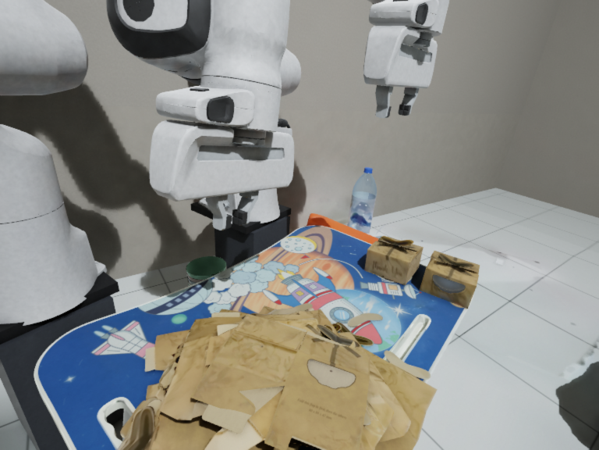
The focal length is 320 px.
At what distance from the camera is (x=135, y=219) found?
93.2 cm

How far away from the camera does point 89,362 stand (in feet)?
1.266

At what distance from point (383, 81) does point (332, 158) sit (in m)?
0.846

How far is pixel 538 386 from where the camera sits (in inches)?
28.54

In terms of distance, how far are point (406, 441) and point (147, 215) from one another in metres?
0.878

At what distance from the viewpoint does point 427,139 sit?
5.219 ft

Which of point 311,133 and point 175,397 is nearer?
point 175,397

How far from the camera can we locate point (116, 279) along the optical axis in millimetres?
968

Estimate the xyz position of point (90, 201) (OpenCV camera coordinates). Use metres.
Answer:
(-0.562, -0.064, 0.847)

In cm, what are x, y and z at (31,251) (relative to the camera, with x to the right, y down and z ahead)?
(-34.2, 3.4, 40.3)

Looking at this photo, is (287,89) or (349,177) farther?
(349,177)

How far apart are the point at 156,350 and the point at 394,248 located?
1.420ft

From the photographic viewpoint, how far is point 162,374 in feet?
1.216

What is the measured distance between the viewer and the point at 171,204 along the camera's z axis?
976 millimetres

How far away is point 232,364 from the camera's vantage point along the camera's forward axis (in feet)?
1.083

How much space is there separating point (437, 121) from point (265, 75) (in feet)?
4.907

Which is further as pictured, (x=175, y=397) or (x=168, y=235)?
(x=168, y=235)
